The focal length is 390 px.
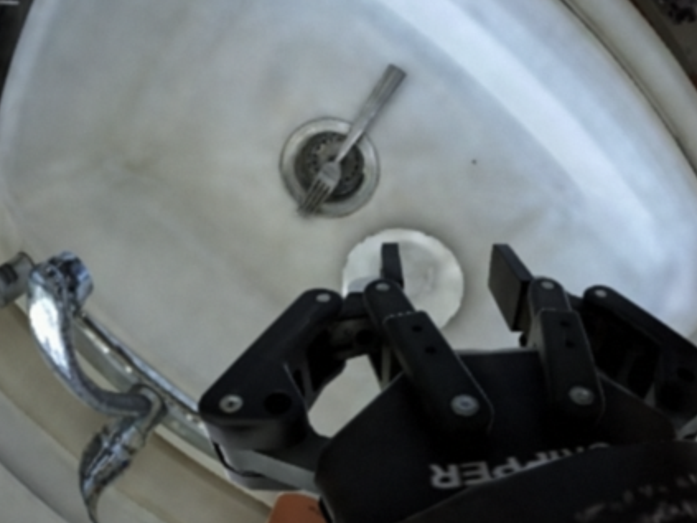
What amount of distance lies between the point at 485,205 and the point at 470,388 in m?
0.379

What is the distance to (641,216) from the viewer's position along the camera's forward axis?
0.764ft

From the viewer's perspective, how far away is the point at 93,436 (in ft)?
0.887

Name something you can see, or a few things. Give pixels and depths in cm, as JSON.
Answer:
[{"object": "faucet spout", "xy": [50, 297], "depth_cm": 12.3}, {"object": "faucet handle", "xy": [107, 471], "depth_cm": 25.3}, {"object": "silver fork", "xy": [379, 99], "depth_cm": 39.0}]

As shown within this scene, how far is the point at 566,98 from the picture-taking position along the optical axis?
0.193 meters

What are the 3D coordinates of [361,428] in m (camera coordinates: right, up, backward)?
(0.002, -0.033, -0.073)

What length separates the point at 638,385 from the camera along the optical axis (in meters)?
0.095

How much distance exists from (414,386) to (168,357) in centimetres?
34.2

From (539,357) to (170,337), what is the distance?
369mm

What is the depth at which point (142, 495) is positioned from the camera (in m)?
0.345

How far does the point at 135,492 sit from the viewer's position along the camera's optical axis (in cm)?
34.3

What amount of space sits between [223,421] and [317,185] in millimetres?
420

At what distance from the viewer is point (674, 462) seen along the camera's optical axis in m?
0.029

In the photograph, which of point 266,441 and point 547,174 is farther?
point 547,174

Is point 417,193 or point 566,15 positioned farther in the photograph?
point 417,193

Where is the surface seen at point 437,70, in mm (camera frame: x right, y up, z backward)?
(88, 195, -358)

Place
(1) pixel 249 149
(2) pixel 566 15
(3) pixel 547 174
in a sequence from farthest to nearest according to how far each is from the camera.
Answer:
(1) pixel 249 149 → (3) pixel 547 174 → (2) pixel 566 15

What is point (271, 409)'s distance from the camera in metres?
0.080
